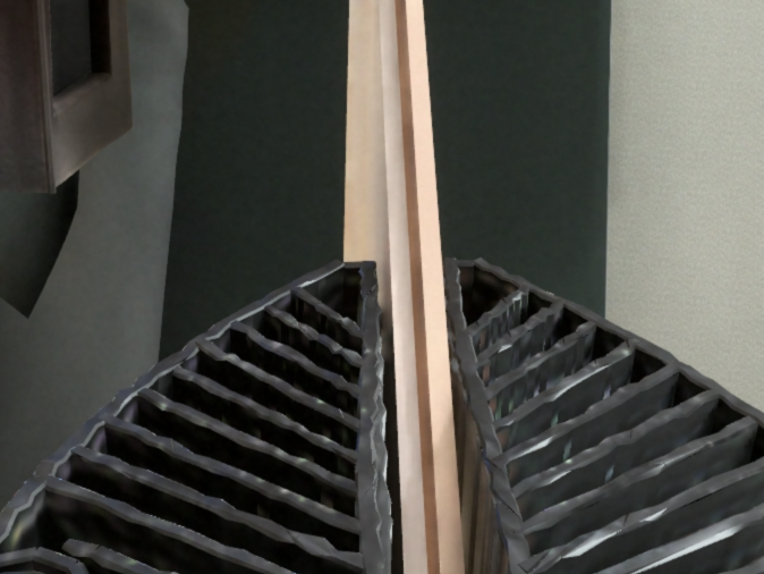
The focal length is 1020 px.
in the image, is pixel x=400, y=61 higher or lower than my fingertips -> higher
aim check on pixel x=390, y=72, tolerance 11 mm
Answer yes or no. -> no
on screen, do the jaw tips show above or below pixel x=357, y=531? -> above
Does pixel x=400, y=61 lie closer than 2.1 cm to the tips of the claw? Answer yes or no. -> no
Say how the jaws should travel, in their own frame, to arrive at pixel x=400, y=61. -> right by 1 mm, up by 25 mm and forward by 21 mm
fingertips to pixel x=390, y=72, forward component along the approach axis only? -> 13 mm
